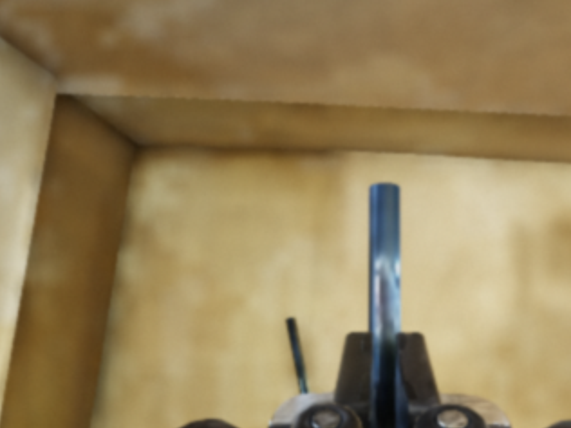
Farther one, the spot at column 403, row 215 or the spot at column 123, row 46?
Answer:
Probably the spot at column 403, row 215.
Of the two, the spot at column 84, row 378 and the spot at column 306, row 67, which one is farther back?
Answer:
The spot at column 84, row 378 sits farther back.
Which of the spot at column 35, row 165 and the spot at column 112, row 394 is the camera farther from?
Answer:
The spot at column 112, row 394 is farther.
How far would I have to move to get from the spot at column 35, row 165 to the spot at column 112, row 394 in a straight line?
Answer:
Around 0.124m, point to point.
